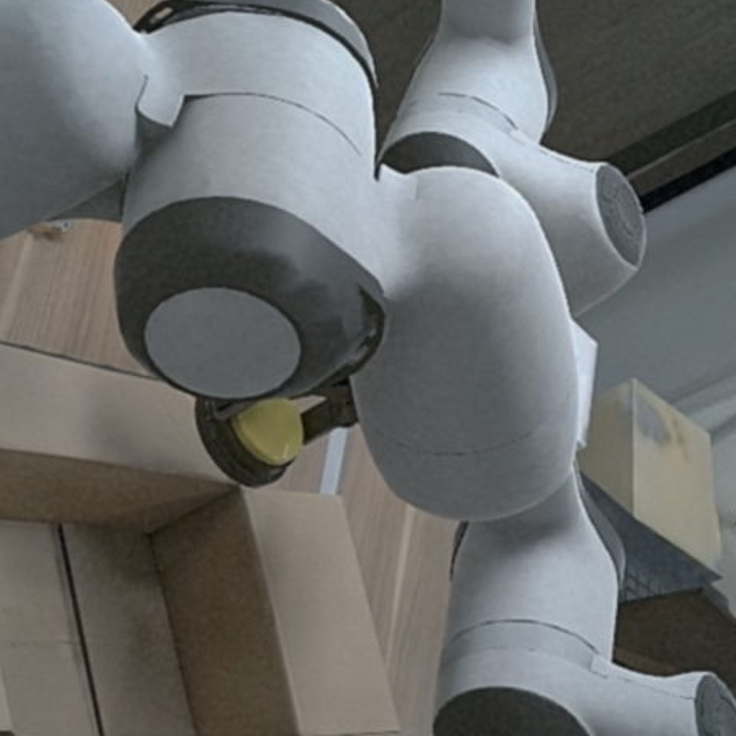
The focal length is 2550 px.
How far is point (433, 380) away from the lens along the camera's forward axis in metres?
1.167

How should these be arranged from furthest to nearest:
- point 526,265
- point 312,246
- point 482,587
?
1. point 482,587
2. point 526,265
3. point 312,246

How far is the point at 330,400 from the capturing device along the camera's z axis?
181.2 cm

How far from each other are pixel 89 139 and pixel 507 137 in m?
0.582

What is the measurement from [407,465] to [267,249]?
185 millimetres

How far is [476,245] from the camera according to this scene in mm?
1144

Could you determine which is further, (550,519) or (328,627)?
(328,627)

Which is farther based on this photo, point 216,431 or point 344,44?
point 216,431

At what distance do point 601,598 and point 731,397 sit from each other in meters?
2.252

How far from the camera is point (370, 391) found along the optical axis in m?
1.196

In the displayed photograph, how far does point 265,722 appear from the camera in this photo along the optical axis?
1.880 m

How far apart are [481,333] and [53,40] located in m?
0.232

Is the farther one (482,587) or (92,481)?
(92,481)

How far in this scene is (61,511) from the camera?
188.1cm

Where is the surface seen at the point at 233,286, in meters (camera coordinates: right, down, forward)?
(-0.056, -0.034, 1.067)

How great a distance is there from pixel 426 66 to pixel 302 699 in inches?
19.03

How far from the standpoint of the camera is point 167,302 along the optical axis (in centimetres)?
107.6

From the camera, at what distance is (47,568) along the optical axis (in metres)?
1.872

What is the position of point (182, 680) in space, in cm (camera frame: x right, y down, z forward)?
(-14.1, 23.7, 193.7)

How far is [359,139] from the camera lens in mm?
1147

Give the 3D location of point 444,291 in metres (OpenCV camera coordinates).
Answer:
(0.034, -0.034, 1.141)

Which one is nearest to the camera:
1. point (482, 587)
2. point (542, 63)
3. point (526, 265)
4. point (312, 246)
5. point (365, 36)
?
point (312, 246)

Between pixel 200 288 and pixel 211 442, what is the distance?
0.750 metres
